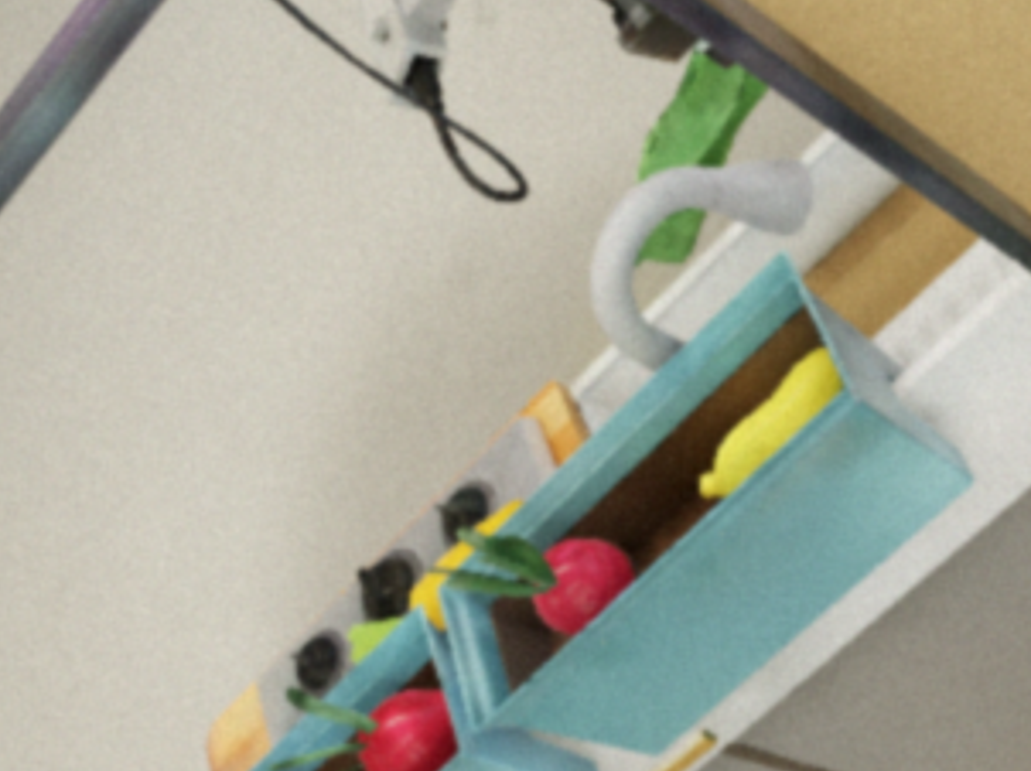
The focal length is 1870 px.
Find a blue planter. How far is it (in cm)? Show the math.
Position in the image: (865, 472)
Endpoints: (507, 726), (889, 355)
Apparent size = √((889 − 507)² + (726 − 355)²) = 533 px
Actual size ≈ 25.9 cm
Distance from the camera = focal length × actual size ÷ apparent size = 1870 × 25.9 ÷ 533 = 90.9 cm
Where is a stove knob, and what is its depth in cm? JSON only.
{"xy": [380, 585], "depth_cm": 122.6}
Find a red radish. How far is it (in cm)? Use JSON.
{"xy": [558, 595], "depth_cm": 90.2}
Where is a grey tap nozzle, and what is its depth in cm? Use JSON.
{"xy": [616, 308], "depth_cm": 88.2}
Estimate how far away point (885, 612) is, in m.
1.028
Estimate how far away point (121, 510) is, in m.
2.671
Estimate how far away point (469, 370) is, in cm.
222.8
